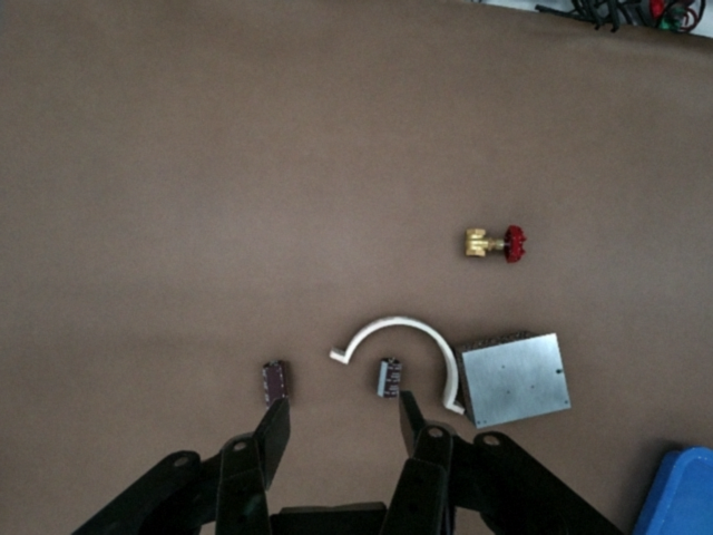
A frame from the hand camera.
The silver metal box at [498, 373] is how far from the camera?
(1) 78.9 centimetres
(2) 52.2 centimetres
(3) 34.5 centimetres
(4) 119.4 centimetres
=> 3
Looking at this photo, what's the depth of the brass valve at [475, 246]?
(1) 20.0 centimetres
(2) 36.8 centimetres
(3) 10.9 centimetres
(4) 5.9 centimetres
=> 2
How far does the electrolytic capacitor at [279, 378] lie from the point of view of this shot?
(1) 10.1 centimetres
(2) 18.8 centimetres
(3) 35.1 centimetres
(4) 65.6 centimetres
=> 3
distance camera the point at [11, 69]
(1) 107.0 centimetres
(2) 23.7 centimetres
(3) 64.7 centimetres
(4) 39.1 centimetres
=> 4
